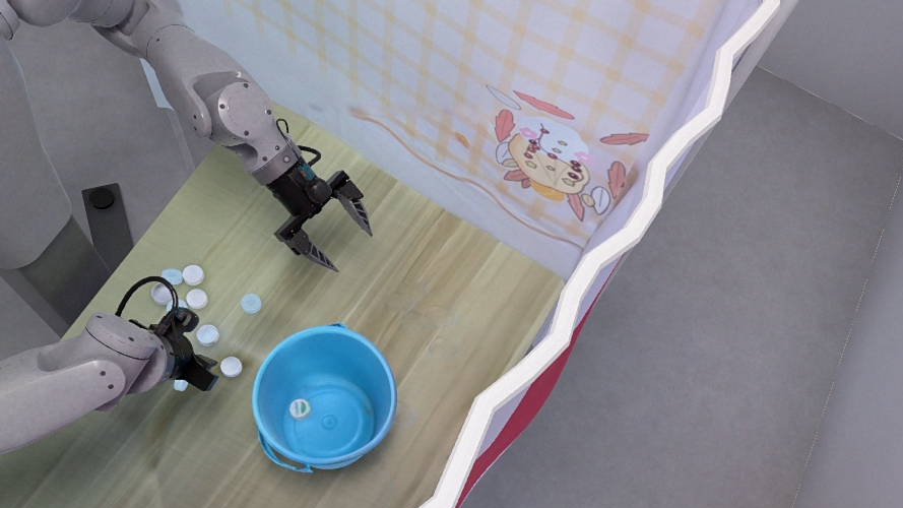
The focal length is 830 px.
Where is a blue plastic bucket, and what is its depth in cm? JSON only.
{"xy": [294, 371], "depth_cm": 130.3}
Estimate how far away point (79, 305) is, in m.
1.434
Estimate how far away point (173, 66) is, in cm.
114.0
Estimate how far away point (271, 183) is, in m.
1.169
